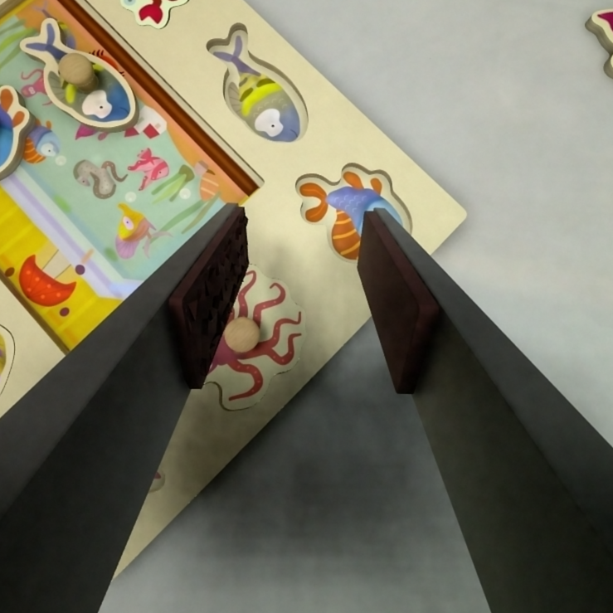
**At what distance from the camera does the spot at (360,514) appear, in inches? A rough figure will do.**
5 inches

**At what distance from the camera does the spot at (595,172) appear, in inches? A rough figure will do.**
6 inches

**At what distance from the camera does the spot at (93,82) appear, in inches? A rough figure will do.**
5 inches

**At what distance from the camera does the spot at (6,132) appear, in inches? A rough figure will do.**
5 inches

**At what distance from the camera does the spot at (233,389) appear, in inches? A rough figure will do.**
5 inches

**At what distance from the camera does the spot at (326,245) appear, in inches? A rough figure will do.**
5 inches

